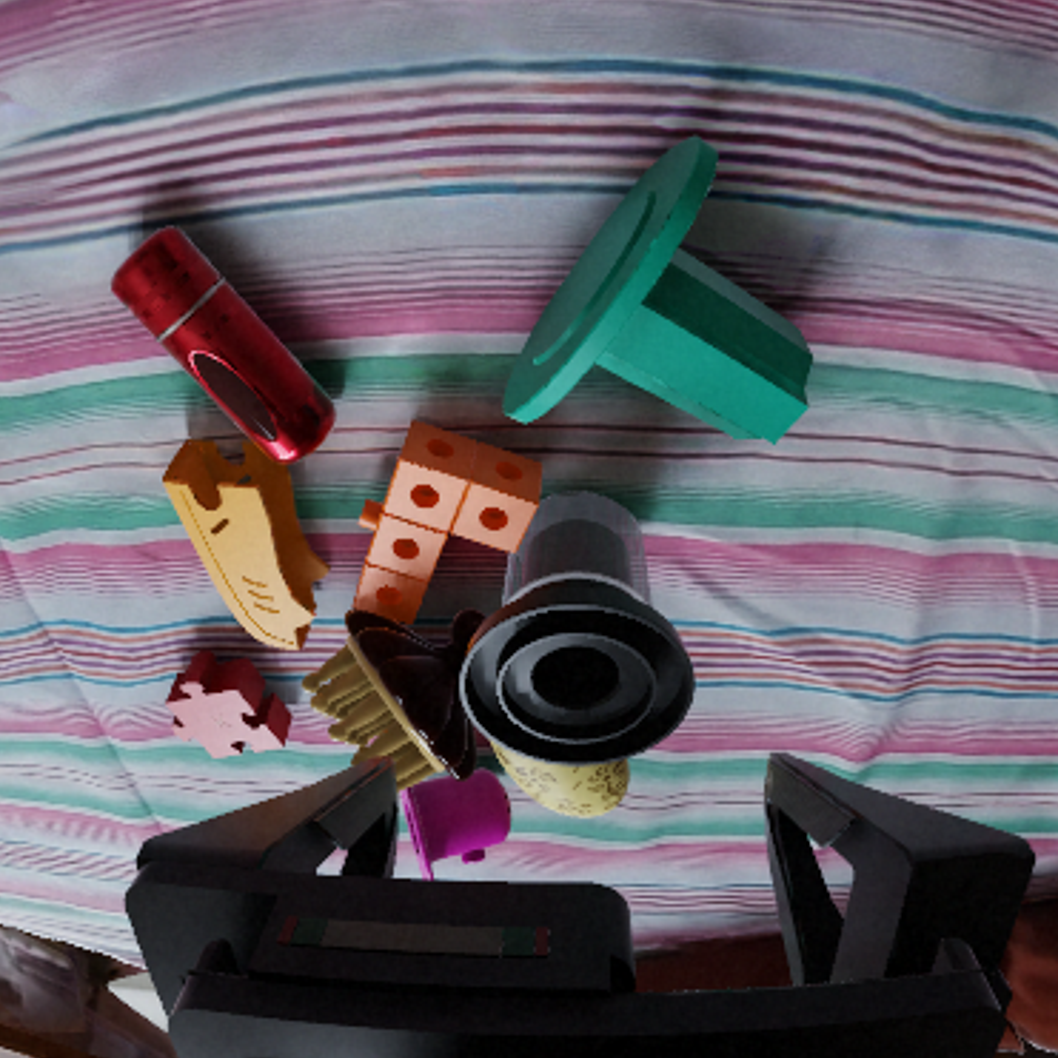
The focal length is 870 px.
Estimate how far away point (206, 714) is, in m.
0.313
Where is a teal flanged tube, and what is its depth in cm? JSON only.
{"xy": [634, 289], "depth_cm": 17.2}
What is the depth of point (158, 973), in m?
0.112
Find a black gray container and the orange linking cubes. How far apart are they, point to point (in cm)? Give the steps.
Black gray container: at (583, 594), depth ~ 20.8 cm
Orange linking cubes: at (400, 548), depth ~ 25.5 cm
Offset in the image plane ~ 5.6 cm
Depth offset = 25.5 - 20.8 = 4.7 cm
Total distance = sqrt(offset in the image plane**2 + depth offset**2) = sqrt(5.6**2 + 4.7**2) = 7.3 cm
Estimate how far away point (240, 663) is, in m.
0.313
